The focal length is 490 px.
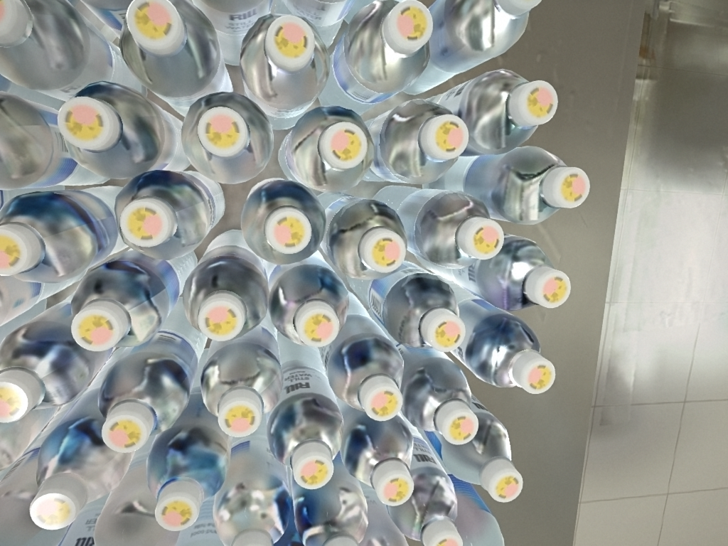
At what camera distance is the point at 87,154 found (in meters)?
0.30

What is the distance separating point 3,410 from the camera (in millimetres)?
291

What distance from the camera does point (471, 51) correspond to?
0.36 meters

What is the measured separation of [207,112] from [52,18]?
10.7 centimetres

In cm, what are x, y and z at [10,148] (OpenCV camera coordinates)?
(-21.0, -7.4, 29.4)

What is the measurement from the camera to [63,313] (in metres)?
0.37

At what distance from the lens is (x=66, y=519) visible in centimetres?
31.1

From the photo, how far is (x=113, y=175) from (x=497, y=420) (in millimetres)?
356

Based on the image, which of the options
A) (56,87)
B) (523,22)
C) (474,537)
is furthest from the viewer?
(474,537)

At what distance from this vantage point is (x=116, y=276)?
0.33 m

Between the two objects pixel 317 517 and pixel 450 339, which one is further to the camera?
pixel 317 517

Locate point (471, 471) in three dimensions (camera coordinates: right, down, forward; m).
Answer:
(0.088, 0.162, 0.402)

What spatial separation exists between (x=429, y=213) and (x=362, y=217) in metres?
0.06

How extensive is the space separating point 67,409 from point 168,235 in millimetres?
298

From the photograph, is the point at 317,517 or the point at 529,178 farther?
the point at 317,517

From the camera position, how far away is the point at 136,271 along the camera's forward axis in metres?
0.34

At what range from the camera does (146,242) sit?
28.9 cm
